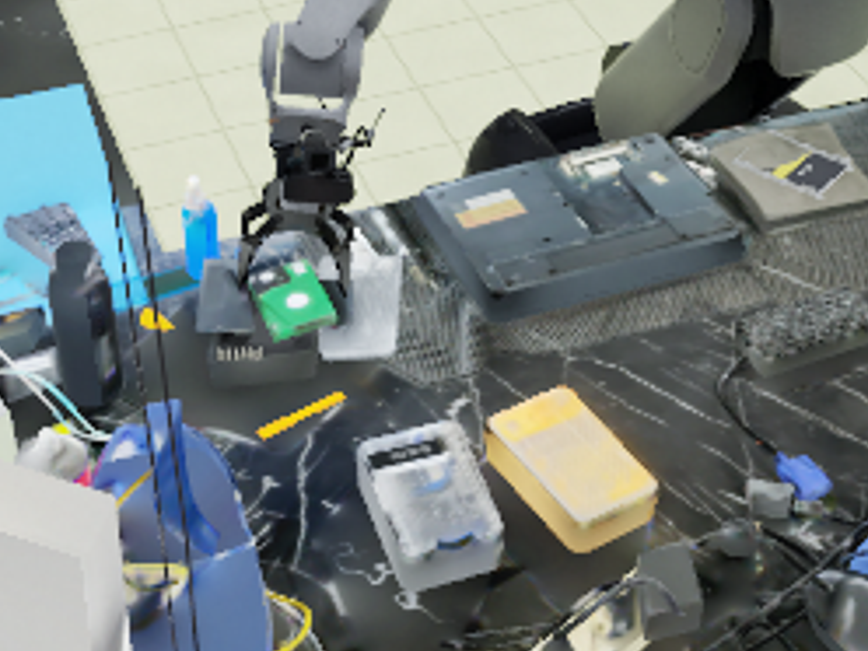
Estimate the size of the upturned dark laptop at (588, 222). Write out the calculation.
Physical span ≈ 30.4 cm
Endpoints: (446, 258), (713, 192)
Apparent span = sqrt((713 - 446)^2 + (258 - 192)^2) = 275 px
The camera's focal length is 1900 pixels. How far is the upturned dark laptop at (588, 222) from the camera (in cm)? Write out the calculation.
Distance = focal length * physical span / apparent span = 1900 * 30.4 / 275 = 210.0 cm
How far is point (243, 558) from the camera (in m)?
1.610
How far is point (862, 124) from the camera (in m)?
2.206
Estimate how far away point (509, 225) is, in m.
2.061
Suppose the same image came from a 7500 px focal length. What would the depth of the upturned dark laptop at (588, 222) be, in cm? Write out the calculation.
Distance = focal length * physical span / apparent span = 7500 * 30.4 / 275 = 829.1 cm
